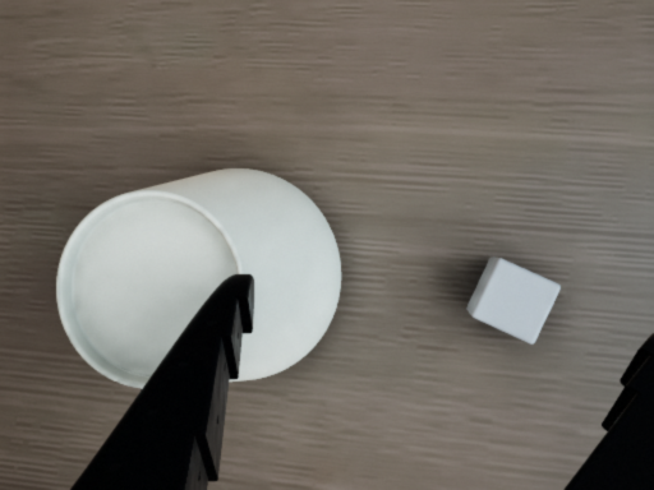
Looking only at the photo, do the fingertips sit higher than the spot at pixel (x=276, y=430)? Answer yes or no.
Yes

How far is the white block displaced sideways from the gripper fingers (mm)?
Right by 49 mm

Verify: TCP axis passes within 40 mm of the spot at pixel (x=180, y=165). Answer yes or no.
No

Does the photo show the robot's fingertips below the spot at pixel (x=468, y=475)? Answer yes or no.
No

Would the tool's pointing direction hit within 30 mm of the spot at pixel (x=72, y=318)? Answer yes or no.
No

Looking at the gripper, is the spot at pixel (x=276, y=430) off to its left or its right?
Left

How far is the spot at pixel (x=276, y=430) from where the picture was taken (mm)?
214 mm

